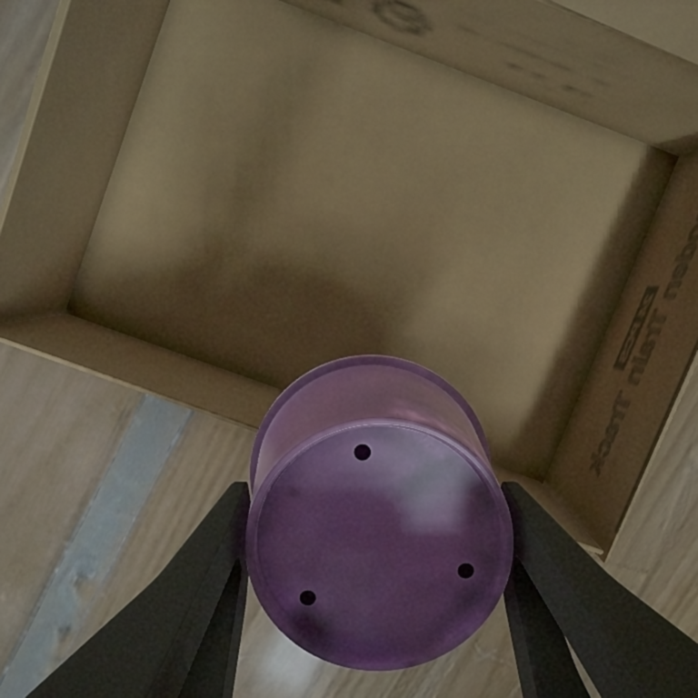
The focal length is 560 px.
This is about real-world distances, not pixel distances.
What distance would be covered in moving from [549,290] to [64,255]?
184 millimetres

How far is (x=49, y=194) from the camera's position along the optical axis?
6.96 inches

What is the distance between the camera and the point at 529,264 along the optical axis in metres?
0.222

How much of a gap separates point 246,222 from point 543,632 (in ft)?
0.560

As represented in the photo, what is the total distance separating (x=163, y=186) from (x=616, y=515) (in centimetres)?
19.6

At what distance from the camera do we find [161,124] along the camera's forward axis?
0.214m

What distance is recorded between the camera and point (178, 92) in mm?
212

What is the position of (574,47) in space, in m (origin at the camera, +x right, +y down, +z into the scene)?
(0.069, -0.092, 0.171)

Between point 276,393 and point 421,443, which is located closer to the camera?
point 421,443

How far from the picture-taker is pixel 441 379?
137 mm

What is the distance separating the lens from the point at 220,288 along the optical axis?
0.222 meters

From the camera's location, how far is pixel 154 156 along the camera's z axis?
21.5 centimetres

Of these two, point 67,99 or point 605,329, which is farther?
point 605,329

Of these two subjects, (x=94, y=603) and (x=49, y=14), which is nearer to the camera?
(x=49, y=14)

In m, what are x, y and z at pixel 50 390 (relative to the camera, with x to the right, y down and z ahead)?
(-0.122, 0.017, 0.229)

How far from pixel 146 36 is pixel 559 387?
205 millimetres

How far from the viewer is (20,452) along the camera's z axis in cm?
23.3
